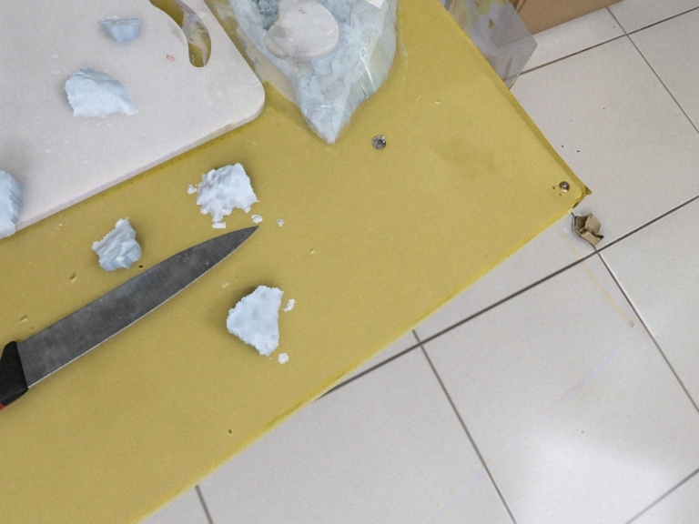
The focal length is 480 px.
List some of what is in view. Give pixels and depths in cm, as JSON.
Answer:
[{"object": "knife", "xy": [69, 330], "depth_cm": 32.4}]

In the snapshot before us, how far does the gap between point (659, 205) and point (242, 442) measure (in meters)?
0.71

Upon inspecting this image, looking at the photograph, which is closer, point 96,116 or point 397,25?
point 96,116

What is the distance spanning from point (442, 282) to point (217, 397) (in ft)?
0.62

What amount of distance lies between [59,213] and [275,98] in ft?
0.63

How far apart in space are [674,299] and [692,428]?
0.573 ft

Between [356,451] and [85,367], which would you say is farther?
[356,451]

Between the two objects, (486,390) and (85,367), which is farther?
(486,390)

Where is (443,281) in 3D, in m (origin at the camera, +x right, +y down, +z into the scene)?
(0.075, 0.016, 0.383)

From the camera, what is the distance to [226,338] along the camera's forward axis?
343 millimetres

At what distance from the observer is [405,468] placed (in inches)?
22.04

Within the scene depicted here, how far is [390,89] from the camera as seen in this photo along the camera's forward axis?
431 millimetres

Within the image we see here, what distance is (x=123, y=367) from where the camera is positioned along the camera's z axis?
0.33m

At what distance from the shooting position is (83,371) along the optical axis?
322 millimetres

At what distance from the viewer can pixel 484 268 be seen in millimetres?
392

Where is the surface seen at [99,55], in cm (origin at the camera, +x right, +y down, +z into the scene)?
(-20.2, -16.8, 38.7)

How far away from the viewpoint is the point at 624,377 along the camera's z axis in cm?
63.7

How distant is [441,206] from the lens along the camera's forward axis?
403mm
